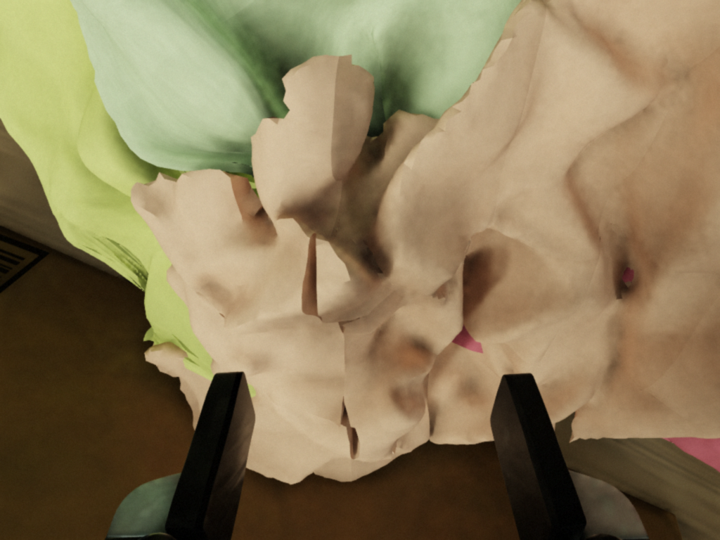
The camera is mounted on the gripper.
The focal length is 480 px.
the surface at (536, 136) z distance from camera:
129 millimeters.
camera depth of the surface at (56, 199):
201 millimeters.
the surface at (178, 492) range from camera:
93 millimeters.
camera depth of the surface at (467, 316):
198 millimeters.
